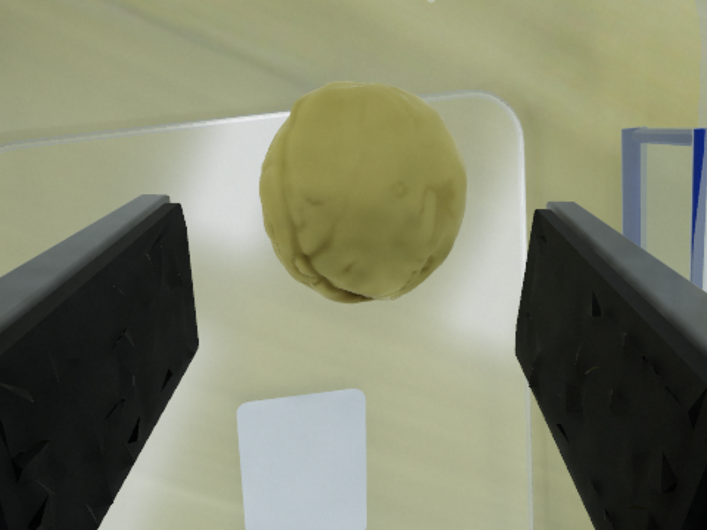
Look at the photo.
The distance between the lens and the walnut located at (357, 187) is 8.1 cm.
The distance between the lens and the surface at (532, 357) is 7.4 cm.
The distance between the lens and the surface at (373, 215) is 8.2 cm.
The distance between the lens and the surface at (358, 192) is 8.1 cm.
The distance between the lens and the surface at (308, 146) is 8.4 cm.
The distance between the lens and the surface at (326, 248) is 8.5 cm.
